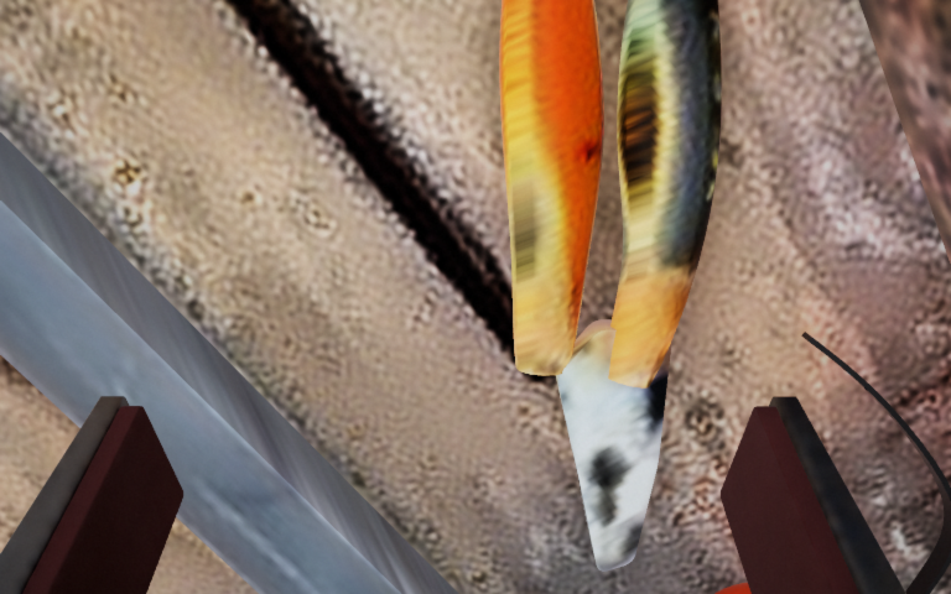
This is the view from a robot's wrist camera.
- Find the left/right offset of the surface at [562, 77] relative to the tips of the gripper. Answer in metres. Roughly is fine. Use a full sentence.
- The horizontal offset in the image from the tool tip to the surface at [562, 77] is 0.03 m to the right.
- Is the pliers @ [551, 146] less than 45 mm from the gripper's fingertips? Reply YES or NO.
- NO
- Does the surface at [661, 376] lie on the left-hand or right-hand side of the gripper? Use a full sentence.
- In the photo, the surface at [661, 376] is found to the right of the gripper.
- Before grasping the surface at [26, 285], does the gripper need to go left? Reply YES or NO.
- YES
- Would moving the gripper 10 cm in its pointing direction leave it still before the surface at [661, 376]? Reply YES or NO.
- NO
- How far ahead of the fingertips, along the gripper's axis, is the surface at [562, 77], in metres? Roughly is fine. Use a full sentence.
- In the gripper's forward direction, the gap from the tips to the surface at [562, 77] measures 0.10 m.
